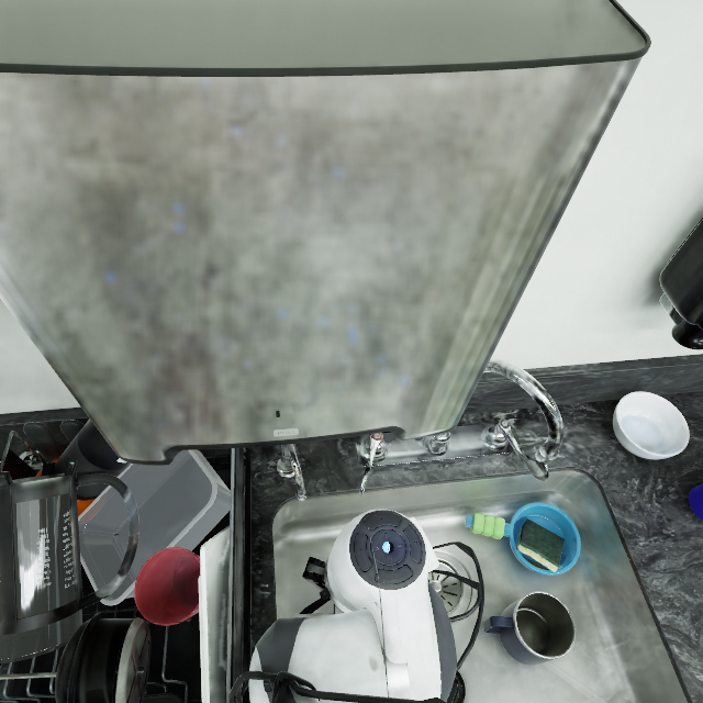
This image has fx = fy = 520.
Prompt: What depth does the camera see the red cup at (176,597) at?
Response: Approximately 622 millimetres

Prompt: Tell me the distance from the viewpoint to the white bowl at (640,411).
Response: Approximately 913 millimetres

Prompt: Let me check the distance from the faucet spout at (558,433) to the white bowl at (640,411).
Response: Approximately 416 millimetres

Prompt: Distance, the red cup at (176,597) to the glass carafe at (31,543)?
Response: Approximately 173 millimetres

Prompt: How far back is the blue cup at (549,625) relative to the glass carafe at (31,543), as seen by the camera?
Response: Approximately 285 millimetres

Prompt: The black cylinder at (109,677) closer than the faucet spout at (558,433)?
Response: Yes

